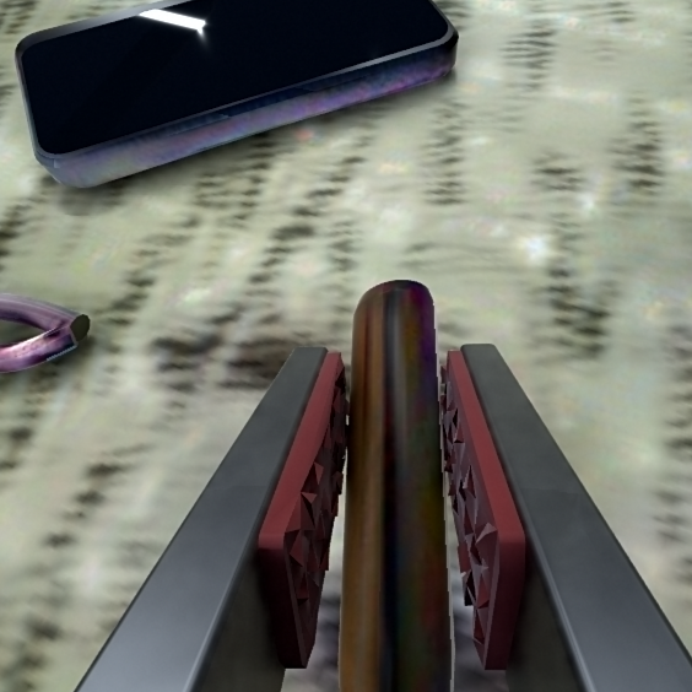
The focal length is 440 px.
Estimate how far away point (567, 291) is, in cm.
12.3
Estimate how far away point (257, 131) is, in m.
0.147
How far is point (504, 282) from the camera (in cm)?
12.5
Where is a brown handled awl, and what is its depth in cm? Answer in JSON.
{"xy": [382, 617], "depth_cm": 5.3}
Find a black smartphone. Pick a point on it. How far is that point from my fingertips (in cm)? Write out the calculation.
Where the fingertips would meet: at (395, 397), depth ≈ 7.3 cm
Black smartphone: at (394, 38), depth ≈ 14.6 cm
Ahead = object depth − fingertip depth = 14.6 − 7.3 = 7.3 cm
Right of the fingertips ≈ 0.1 cm
Down from the fingertips ≈ -11.8 cm
Distance = √(ahead² + right² + down²) = √(7.3² + 0.1² + (-11.8)²) = 13.9 cm
